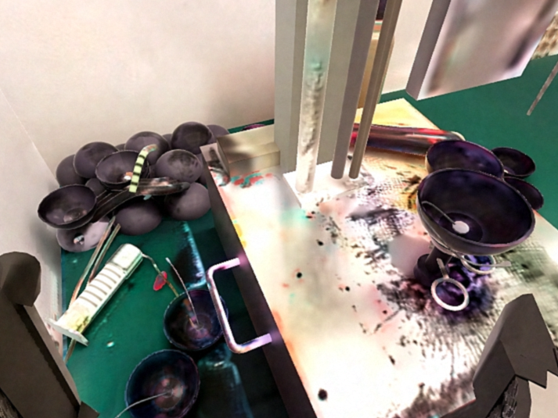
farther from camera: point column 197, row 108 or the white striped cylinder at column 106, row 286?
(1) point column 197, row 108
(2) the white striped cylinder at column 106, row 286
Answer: (1)
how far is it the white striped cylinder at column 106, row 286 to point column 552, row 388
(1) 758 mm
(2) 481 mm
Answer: (2)
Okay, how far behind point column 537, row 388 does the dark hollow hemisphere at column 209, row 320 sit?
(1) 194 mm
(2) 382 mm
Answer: (2)
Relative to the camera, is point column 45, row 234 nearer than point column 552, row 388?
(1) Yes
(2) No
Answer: (2)
